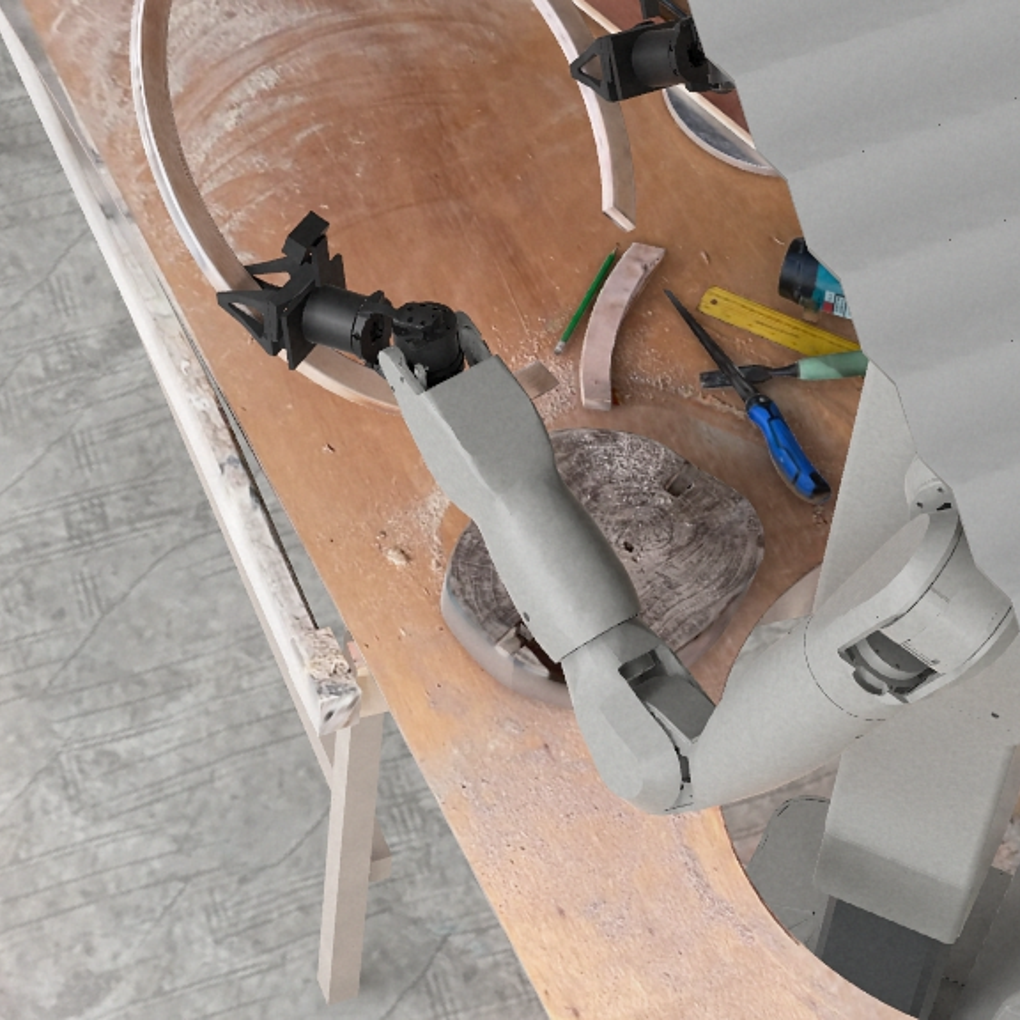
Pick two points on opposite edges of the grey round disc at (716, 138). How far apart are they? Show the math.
Real size ≈ 13.9 cm
Edges: (664, 96), (759, 173)
Size in pixels = √((759 - 664)² + (173 - 96)²) = 122 px
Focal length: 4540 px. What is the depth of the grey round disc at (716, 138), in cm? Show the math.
Depth = focal length × real size / size in pixels = 4540 × 13.9 / 122 = 517.3 cm
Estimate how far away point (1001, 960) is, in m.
4.740
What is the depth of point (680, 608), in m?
4.460
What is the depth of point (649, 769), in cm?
412.5
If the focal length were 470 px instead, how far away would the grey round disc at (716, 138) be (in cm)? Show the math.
Depth = focal length × real size / size in pixels = 470 × 13.9 / 122 = 53.5 cm
